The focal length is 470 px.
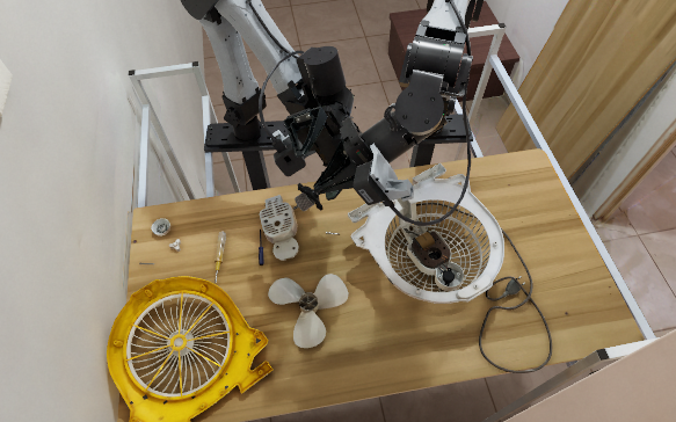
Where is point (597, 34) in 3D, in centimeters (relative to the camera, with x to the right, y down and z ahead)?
(94.2, -64.1, 169.3)

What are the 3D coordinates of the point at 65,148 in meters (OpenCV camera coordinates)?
(-0.469, -0.107, 0.797)

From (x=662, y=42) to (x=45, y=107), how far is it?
5.496 ft

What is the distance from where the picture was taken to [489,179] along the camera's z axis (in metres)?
1.07

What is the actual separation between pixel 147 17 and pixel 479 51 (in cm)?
154.7

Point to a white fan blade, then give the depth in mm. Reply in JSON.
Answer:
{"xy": [307, 329], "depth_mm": 873}

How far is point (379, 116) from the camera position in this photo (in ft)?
7.97

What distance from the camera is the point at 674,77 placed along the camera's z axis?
1.46 metres

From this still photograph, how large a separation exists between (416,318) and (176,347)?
44.6cm

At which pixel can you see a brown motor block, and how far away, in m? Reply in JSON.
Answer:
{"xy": [427, 238], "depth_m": 0.935}

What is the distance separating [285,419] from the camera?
64.86 inches

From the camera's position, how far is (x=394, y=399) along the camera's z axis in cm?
168.0

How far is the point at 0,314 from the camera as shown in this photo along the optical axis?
559 mm

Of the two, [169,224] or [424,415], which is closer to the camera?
[169,224]

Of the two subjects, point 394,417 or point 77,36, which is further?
point 394,417

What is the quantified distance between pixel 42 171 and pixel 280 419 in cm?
125.7

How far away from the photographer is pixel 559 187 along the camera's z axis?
1.05 m

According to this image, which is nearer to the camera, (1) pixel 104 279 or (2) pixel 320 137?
(2) pixel 320 137

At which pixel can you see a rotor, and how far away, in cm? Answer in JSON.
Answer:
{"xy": [307, 197], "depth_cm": 66.7}

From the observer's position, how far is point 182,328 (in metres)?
0.89

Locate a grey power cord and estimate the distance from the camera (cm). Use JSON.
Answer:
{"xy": [513, 285], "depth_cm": 90.6}

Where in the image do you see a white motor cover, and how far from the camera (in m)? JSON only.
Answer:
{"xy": [284, 238], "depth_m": 0.969}

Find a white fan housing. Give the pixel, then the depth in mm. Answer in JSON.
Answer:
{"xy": [372, 237], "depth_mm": 900}
